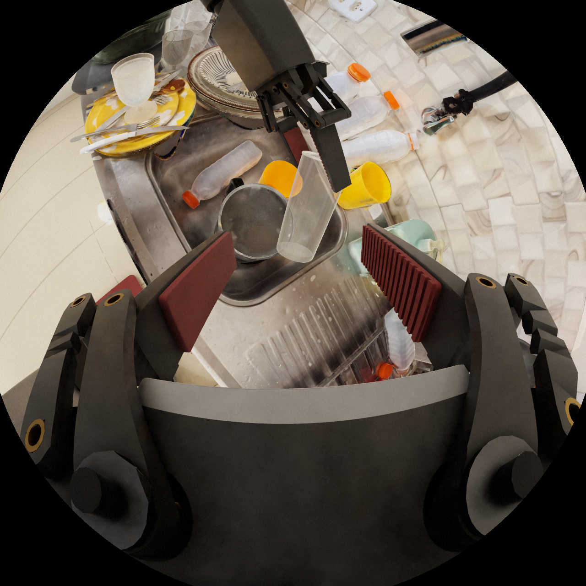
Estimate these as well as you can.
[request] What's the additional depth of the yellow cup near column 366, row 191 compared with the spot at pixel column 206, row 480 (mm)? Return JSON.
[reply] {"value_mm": 342}
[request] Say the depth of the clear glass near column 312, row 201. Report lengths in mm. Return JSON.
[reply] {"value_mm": 213}
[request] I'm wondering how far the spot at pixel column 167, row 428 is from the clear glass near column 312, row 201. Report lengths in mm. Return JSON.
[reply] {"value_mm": 228}
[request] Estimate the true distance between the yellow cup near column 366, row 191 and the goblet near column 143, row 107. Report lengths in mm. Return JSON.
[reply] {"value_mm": 461}
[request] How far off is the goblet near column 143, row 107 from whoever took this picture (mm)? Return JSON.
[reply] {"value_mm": 211}
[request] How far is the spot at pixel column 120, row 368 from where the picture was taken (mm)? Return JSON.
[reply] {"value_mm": 22}
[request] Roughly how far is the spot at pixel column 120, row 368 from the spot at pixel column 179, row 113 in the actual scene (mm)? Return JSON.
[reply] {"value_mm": 452}
